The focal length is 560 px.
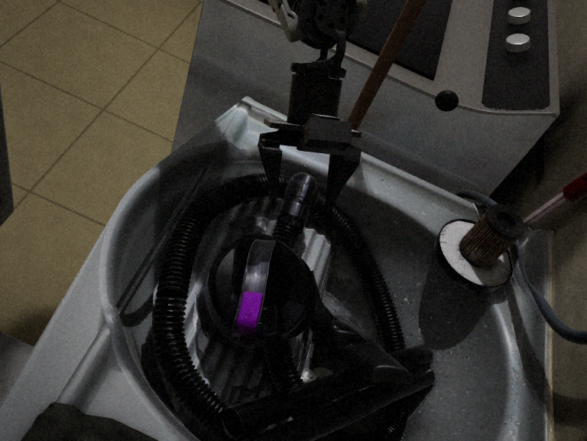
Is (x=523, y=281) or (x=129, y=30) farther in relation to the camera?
(x=129, y=30)

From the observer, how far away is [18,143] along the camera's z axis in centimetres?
183.5

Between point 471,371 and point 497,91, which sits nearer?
point 471,371

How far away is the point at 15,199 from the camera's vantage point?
171.1 centimetres

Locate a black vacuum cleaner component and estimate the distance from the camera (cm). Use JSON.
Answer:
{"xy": [255, 291], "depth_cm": 64.6}

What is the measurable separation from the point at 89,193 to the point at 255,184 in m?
1.134

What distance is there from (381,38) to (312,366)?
617 mm

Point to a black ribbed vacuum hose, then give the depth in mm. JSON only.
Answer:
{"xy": [184, 230], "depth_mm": 724}

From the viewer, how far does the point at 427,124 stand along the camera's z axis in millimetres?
1060

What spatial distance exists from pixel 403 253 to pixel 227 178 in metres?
0.327

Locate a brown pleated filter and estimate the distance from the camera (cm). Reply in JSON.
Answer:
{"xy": [473, 255], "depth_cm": 85.8}

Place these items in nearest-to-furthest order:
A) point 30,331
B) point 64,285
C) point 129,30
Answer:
point 30,331, point 64,285, point 129,30

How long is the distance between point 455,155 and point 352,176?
10.59 inches

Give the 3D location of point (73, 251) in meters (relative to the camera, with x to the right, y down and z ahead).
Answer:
(-0.657, 0.092, 1.670)

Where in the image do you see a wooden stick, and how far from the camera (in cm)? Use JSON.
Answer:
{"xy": [414, 7], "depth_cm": 74.2}

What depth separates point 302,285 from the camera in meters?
0.716

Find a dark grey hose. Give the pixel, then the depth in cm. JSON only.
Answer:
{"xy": [572, 337], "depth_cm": 66.8}

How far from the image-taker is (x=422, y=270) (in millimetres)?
954

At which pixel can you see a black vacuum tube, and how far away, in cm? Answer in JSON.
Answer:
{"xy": [300, 400], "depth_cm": 68.5}

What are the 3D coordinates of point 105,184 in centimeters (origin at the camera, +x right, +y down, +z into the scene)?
(-62.3, -12.0, 184.8)

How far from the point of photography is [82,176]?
1837mm

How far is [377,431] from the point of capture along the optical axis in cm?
82.5

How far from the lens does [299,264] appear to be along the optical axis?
72.9cm
